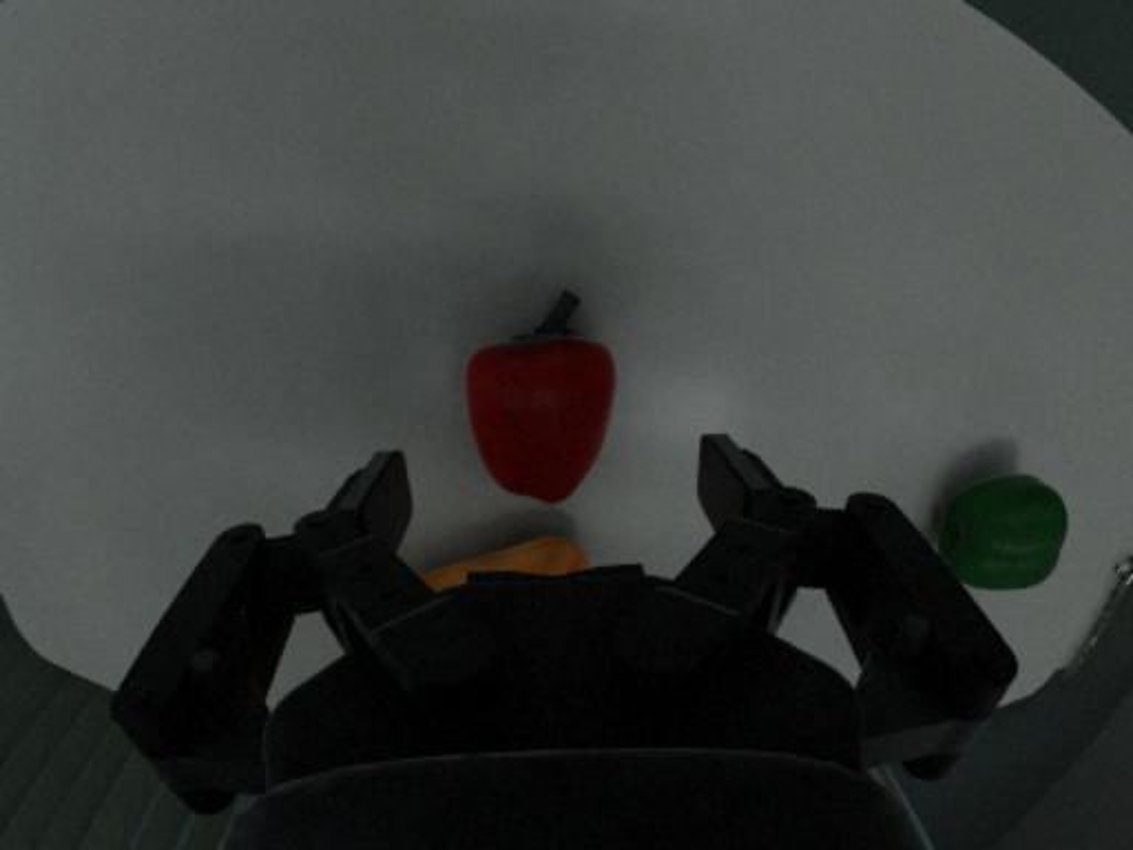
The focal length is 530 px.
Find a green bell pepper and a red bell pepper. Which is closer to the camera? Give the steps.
Green bell pepper: at (1027, 538), depth ≈ 22.2 cm
Red bell pepper: at (552, 408), depth ≈ 18.9 cm
Depths: 18.9 < 22.2
Answer: red bell pepper
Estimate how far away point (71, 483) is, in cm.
25.1
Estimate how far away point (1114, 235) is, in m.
0.228
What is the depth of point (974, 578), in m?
0.245
